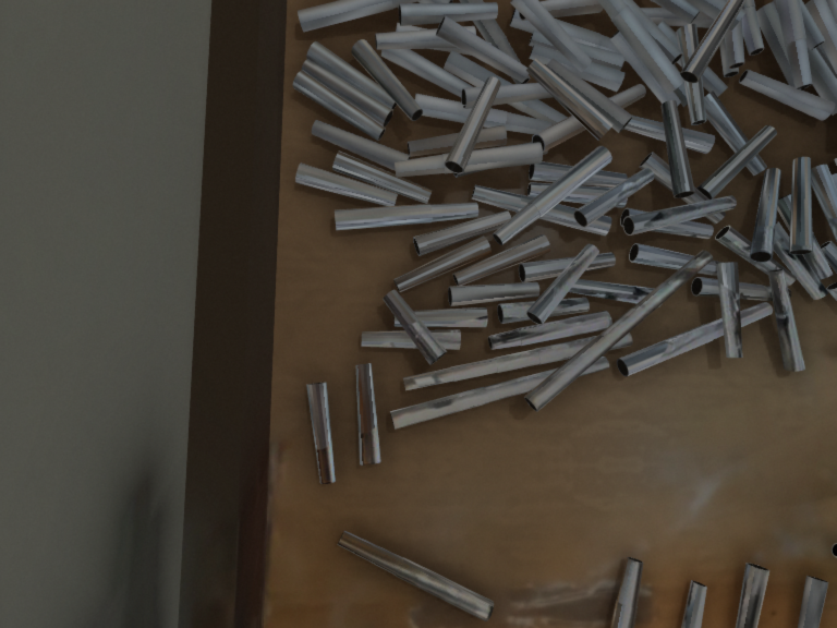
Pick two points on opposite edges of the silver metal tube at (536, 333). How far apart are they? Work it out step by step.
Actual size ≈ 5.3 cm
Edges: (488, 343), (611, 318)
Size in the image = √((611 - 488)² + (343 - 318)²) = 126 px
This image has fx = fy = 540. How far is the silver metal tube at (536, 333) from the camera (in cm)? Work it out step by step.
Distance from the camera = focal length · actual size / size in the image = 540 · 5.3 / 126 = 22.7 cm
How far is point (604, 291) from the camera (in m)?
0.23
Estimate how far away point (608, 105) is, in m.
0.22
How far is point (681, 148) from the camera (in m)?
0.23
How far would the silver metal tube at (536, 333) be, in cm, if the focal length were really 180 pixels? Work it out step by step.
Distance from the camera = focal length · actual size / size in the image = 180 · 5.3 / 126 = 7.6 cm
